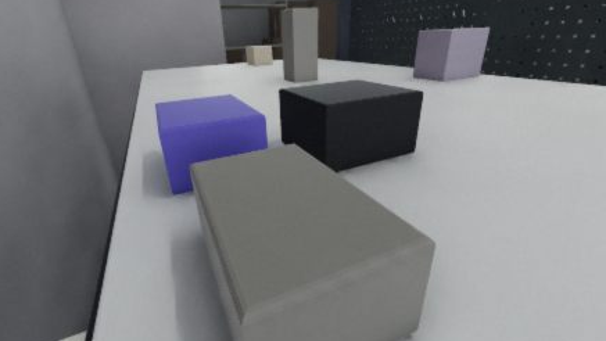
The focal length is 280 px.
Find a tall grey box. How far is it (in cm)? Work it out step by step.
Location: (301, 61)
Edge pixels: (283, 45), (317, 45)
Apparent size = 317 - 283 = 34 px
True size ≈ 6.4 cm
Depth = focal length · true size / apparent size = 280 · 6.4 / 34 = 52.7 cm
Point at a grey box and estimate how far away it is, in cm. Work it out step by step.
Location: (276, 239)
Edge pixels: (220, 292), (425, 234)
Apparent size = √((425 - 220)² + (292 - 234)²) = 213 px
True size ≈ 5.3 cm
Depth = focal length · true size / apparent size = 280 · 5.3 / 213 = 7.0 cm
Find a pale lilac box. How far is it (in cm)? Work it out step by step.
Location: (462, 61)
Edge pixels: (451, 29), (451, 80)
Apparent size = 80 - 29 = 51 px
True size ≈ 8.1 cm
Depth = focal length · true size / apparent size = 280 · 8.1 / 51 = 44.5 cm
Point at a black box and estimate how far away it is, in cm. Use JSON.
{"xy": [344, 140], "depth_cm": 17.5}
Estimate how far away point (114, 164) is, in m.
1.18
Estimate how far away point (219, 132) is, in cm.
16.2
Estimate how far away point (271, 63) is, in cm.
89.1
